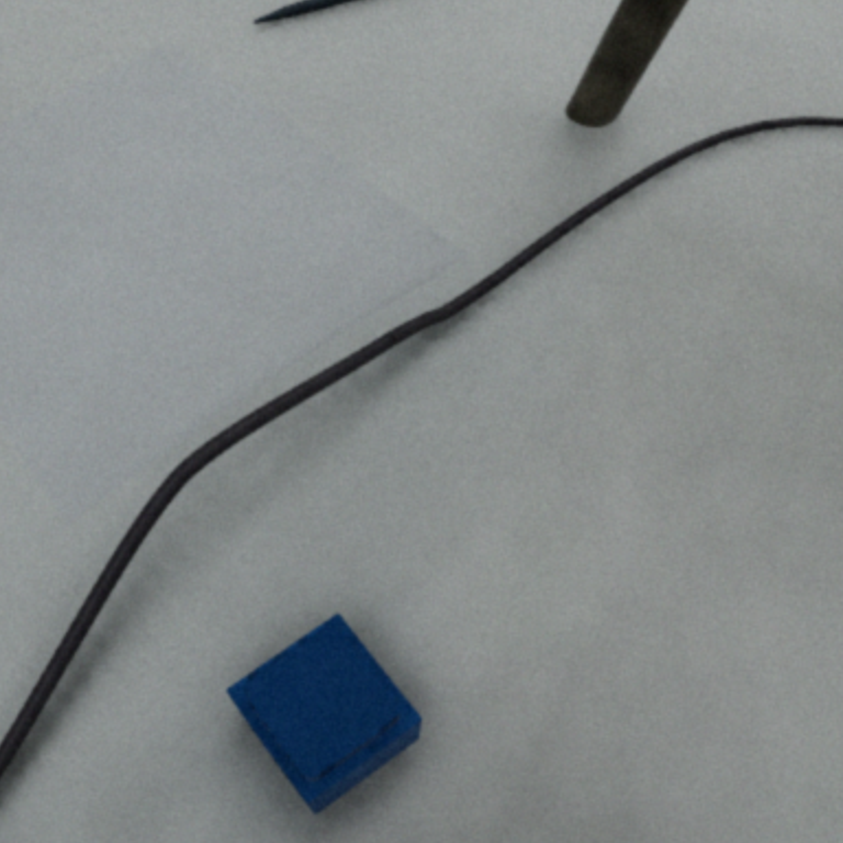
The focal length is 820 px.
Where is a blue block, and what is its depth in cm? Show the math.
Pixel: (299, 697)
Opposite edges: (270, 753), (383, 669)
Size in pixels = √((383 − 270)² + (753 − 669)²) = 141 px
Actual size ≈ 3.2 cm
Depth = focal length × actual size ÷ size in pixels = 820 × 3.2 ÷ 141 = 18.6 cm
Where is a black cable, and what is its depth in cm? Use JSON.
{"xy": [84, 620], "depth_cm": 17.5}
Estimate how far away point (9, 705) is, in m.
0.181
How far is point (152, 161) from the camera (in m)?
0.280
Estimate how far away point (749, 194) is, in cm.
31.2
